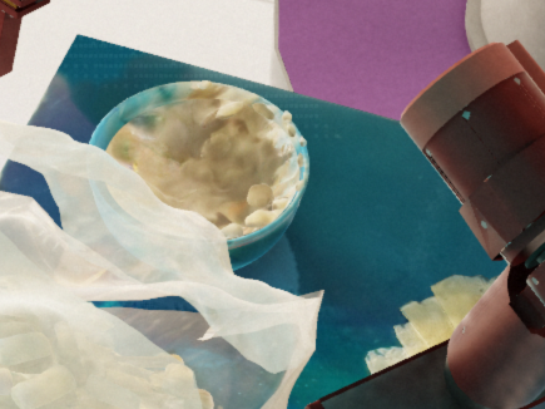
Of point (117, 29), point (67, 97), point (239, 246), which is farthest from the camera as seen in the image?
point (117, 29)

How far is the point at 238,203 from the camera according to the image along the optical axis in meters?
1.667

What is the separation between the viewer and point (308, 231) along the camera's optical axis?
1682 millimetres

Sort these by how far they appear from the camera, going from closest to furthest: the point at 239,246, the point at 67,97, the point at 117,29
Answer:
the point at 239,246 → the point at 67,97 → the point at 117,29

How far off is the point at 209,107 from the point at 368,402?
377mm

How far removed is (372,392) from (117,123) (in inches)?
14.79

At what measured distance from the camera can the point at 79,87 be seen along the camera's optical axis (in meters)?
1.750

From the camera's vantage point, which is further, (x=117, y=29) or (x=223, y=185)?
(x=117, y=29)

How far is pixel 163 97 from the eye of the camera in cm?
168.0

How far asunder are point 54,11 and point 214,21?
5.95 inches

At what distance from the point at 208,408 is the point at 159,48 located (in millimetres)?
1433

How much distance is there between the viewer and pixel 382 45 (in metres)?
2.413

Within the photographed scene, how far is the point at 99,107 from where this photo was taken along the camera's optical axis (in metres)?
1.740

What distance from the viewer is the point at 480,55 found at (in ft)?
4.026

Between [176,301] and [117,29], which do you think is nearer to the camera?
[176,301]

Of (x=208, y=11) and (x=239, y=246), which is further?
(x=208, y=11)

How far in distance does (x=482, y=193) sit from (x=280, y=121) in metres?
0.460

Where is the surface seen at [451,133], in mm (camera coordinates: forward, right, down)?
(1224, 72, -28)

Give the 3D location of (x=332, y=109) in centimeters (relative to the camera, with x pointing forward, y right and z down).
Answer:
(174.7, 3.4, -5.4)

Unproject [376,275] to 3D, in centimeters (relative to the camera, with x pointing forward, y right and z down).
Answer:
(166.3, 5.7, 3.8)

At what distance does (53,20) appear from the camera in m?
2.874

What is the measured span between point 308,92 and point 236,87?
696mm

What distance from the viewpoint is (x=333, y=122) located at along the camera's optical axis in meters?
1.740
